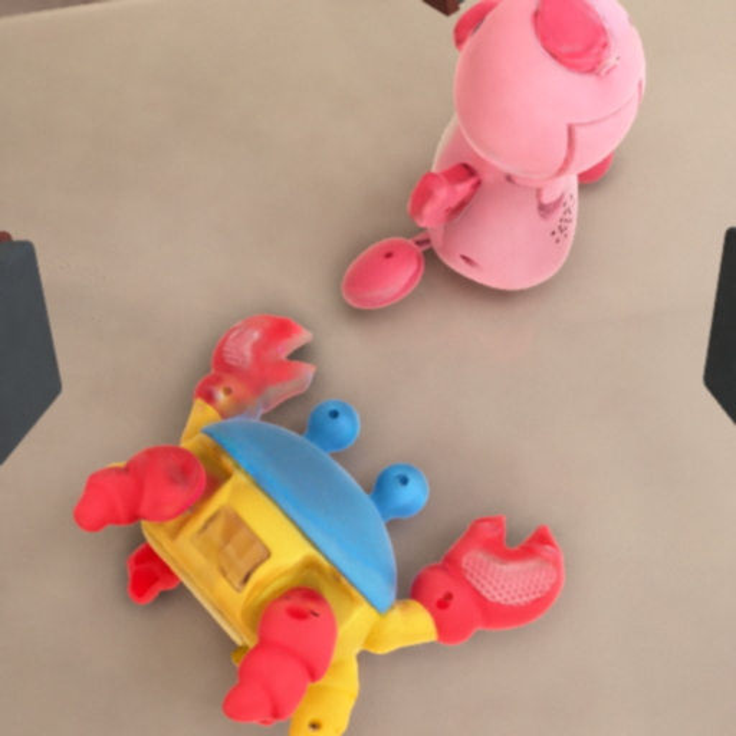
<question>Work out how far the pink toy animal located at column 473, row 200 is from the camera's viewpoint. Measure in mm.</question>
<answer>344</answer>
<question>Which one is more in the foreground, the surface at column 558, row 729 or the surface at column 490, row 48?</question>
<answer>surface at column 490, row 48</answer>
<question>Compute the depth of the surface at column 226, row 109 in camera coordinates. Measure in mm.</question>
<answer>438</answer>
<question>Which one is closer up, the surface at column 217, row 388 or the surface at column 318, row 201?</question>
<answer>surface at column 217, row 388</answer>
